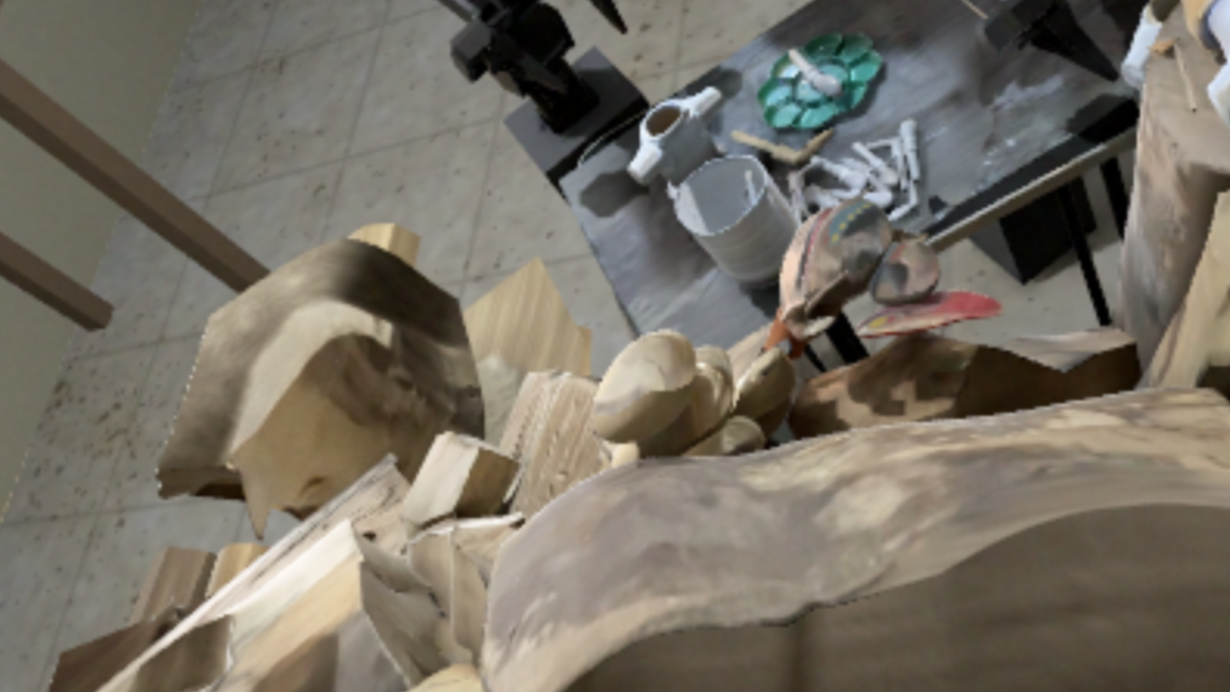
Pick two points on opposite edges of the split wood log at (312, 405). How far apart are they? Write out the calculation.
Real size ≈ 24.9 cm
Edges: (266, 276), (342, 490)
Size in pixels = √((342 - 266)² + (490 - 276)²) = 227 px
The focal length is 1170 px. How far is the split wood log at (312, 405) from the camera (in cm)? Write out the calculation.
Depth = focal length · real size / size in pixels = 1170 · 24.9 / 227 = 128.3 cm
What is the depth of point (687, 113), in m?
1.054
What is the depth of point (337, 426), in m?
1.279
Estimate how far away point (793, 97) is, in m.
1.149
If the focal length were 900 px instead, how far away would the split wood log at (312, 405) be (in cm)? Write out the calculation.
Depth = focal length · real size / size in pixels = 900 · 24.9 / 227 = 98.7 cm
